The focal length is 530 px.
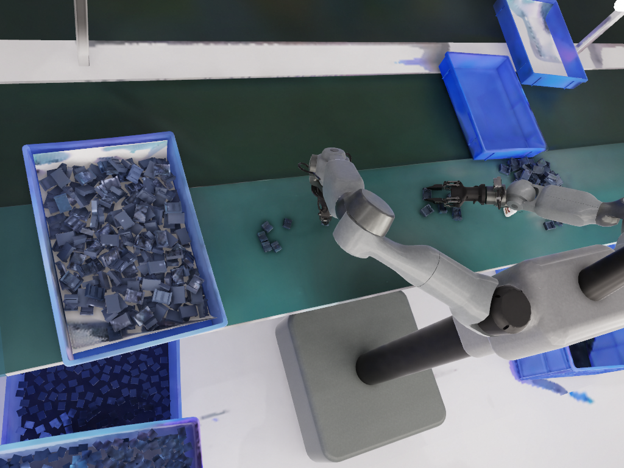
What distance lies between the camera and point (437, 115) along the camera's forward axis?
2.045m

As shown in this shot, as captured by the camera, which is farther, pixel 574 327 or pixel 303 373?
pixel 303 373

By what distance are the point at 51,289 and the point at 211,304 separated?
0.389m

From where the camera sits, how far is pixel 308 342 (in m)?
2.079

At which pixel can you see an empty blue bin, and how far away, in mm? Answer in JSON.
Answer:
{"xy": [481, 77], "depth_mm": 2196}

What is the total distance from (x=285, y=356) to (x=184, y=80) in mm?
1131

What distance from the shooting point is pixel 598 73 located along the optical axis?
252.1cm

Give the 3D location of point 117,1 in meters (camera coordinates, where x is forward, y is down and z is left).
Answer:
(1.724, -0.753, 0.629)

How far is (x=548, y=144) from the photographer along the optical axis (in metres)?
2.206

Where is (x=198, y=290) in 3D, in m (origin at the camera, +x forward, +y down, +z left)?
(1.412, 0.151, 0.300)

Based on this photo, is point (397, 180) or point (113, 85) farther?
point (397, 180)

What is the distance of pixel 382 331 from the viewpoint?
2208 millimetres

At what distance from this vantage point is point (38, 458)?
1.406 m

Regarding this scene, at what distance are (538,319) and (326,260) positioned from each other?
67.7 cm

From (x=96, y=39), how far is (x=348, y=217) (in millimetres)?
1113

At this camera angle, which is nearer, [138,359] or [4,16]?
[4,16]

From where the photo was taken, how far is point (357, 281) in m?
1.638

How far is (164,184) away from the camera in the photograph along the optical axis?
152.3 centimetres
